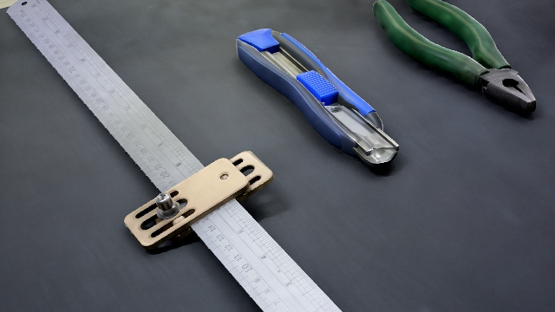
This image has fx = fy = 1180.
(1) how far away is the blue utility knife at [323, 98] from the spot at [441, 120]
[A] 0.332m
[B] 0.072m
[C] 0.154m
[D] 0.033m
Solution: B
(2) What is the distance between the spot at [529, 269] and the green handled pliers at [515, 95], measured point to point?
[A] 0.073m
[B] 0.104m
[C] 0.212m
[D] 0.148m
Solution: D
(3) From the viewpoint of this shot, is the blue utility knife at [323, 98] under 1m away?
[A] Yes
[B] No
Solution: A
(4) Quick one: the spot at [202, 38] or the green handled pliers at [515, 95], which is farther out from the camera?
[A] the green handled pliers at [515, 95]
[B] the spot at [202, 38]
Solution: B
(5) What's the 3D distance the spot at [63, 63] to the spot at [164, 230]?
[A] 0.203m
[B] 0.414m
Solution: A
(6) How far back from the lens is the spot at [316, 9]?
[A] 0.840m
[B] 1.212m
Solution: A
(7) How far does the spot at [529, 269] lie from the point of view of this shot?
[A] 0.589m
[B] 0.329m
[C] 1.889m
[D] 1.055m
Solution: A
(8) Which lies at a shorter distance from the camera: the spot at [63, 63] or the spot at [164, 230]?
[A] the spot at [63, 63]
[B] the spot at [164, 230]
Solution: B
